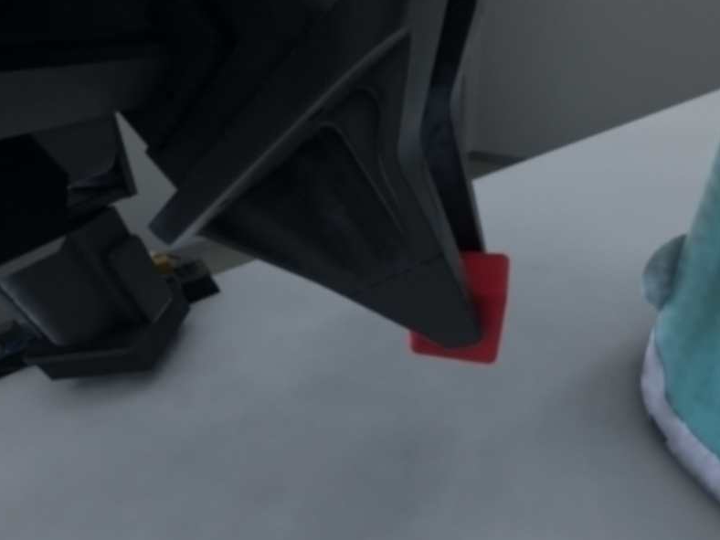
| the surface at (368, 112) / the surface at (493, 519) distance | 0.12 metres. |
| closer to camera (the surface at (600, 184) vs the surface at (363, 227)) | The surface at (363, 227). |
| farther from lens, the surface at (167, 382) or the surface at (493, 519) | The surface at (167, 382). |
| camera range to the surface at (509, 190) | 0.37 metres. |
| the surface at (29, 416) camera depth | 0.17 metres. |
